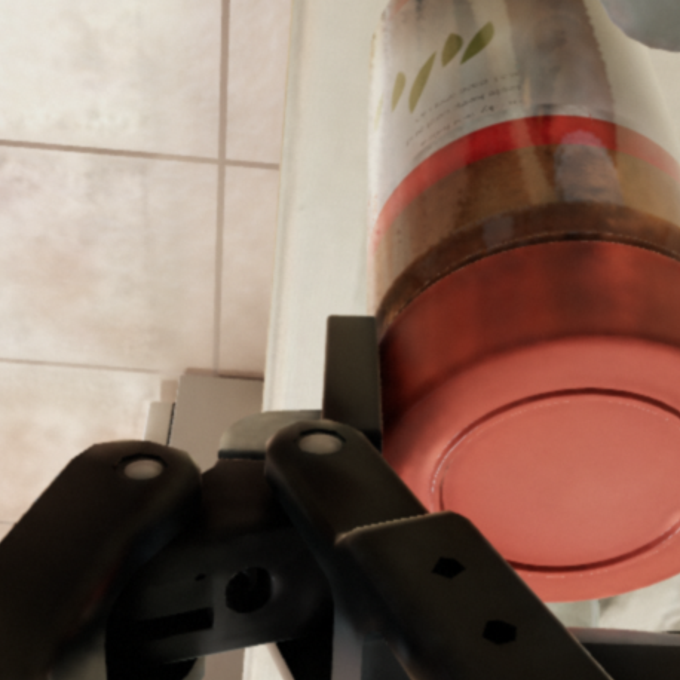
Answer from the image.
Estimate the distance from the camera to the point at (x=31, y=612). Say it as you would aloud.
ninety-three millimetres
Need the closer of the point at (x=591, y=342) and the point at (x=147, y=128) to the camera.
the point at (x=591, y=342)
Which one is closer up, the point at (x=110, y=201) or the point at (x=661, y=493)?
the point at (x=661, y=493)
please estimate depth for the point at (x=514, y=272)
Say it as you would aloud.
one hundred forty-five millimetres
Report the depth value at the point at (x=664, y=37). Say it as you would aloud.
one hundred fifty-six millimetres
